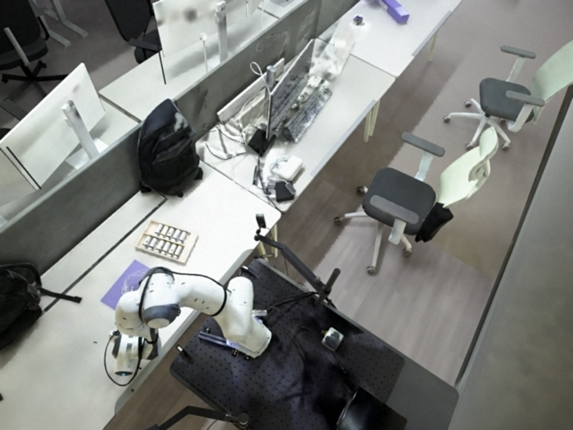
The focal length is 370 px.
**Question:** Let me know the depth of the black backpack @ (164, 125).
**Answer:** 6.1ft

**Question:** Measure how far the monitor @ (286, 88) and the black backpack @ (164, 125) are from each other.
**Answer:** 2.6ft

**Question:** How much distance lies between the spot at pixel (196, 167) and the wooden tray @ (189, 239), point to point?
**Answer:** 1.5ft

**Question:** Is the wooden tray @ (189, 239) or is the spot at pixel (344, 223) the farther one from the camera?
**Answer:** the spot at pixel (344, 223)

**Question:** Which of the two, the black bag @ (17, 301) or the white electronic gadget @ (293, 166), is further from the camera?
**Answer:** the white electronic gadget

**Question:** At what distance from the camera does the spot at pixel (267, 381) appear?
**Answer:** 5.5ft

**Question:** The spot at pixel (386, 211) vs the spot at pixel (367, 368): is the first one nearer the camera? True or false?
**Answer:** false

